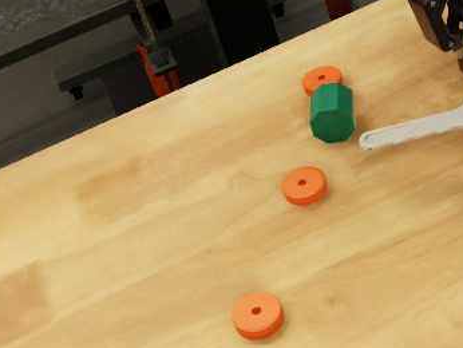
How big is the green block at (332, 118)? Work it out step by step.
Actual size ≈ 5.2 cm
Edges: (332, 82), (332, 143)
Size in pixels = 143 - 82 = 61 px
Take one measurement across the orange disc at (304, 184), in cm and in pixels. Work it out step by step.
Actual size ≈ 3.7 cm
Edges: (283, 192), (326, 178)
Size in pixels = sqrt((326 - 283)^2 + (192 - 178)^2) = 45 px
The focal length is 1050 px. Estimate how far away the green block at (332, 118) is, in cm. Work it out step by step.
Depth = focal length * actual size / size in pixels = 1050 * 5.2 / 61 = 89.5 cm
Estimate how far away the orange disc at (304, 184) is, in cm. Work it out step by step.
Depth = focal length * actual size / size in pixels = 1050 * 3.7 / 45 = 86.3 cm
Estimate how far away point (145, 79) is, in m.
2.193
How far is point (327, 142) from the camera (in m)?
0.914
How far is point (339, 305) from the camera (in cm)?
76.7
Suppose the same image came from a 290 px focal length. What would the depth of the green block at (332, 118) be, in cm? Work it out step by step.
Depth = focal length * actual size / size in pixels = 290 * 5.2 / 61 = 24.7 cm
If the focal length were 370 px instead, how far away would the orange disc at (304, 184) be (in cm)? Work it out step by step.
Depth = focal length * actual size / size in pixels = 370 * 3.7 / 45 = 30.4 cm
